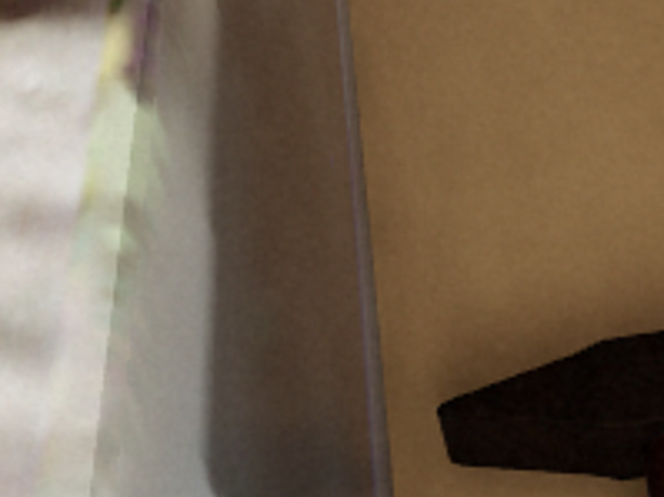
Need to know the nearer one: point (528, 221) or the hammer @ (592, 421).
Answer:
The hammer @ (592, 421).
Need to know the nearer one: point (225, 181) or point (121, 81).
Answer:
Point (121, 81).
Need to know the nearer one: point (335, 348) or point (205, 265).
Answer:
Point (205, 265).
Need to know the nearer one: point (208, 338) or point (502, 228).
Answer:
Point (208, 338).
